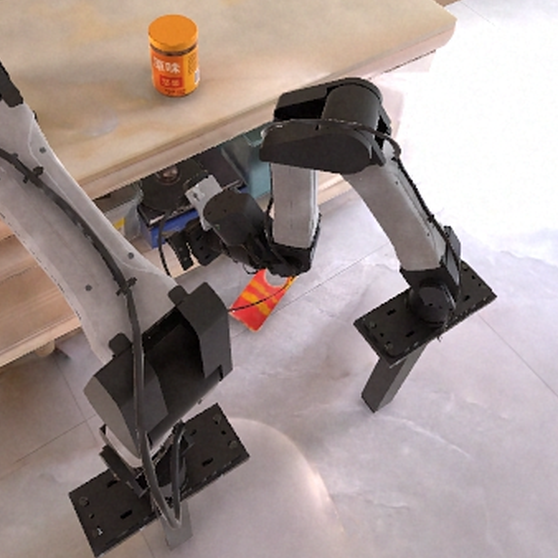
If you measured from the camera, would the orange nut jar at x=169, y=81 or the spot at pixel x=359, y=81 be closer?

The spot at pixel x=359, y=81

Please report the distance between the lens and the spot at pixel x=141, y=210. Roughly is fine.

Approx. 121 centimetres

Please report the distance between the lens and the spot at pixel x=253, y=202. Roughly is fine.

Approx. 86 centimetres

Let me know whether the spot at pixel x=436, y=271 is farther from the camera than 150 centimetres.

No

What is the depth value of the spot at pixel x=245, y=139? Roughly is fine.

Approx. 119 centimetres

